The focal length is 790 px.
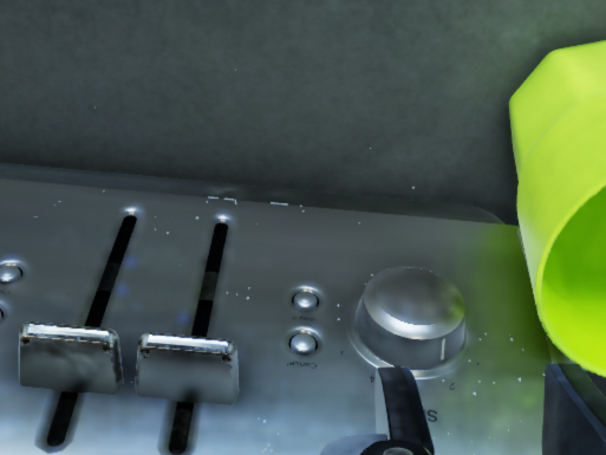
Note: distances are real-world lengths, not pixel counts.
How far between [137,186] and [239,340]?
93 millimetres

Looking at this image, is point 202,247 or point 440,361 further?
point 202,247

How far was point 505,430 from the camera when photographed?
0.233 m

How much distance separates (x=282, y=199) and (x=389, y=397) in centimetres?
17.4

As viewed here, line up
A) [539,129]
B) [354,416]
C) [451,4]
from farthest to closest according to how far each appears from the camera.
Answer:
1. [451,4]
2. [539,129]
3. [354,416]

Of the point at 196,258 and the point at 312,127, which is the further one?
the point at 312,127

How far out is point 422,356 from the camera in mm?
243

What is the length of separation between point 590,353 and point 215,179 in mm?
174

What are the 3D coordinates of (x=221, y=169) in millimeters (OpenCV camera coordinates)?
(-36, -26, 346)

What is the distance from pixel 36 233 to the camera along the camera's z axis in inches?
11.08

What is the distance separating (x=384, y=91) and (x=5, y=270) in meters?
0.162

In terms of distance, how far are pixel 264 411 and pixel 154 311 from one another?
52mm

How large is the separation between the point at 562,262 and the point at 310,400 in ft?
0.372

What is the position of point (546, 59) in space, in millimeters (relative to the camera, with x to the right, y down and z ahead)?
(96, -66, 307)

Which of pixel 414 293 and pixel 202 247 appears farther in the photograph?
pixel 202 247

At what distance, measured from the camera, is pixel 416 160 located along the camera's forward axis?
1.115 feet

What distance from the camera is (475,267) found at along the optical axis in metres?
0.285

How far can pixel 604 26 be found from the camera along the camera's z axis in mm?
304

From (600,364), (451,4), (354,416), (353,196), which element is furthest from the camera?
(353,196)

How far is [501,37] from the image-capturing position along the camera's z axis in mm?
308

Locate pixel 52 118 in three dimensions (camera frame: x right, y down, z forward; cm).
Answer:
(-10.7, -4.7, 33.6)

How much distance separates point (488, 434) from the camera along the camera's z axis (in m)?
0.232

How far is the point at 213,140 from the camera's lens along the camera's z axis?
1.110ft
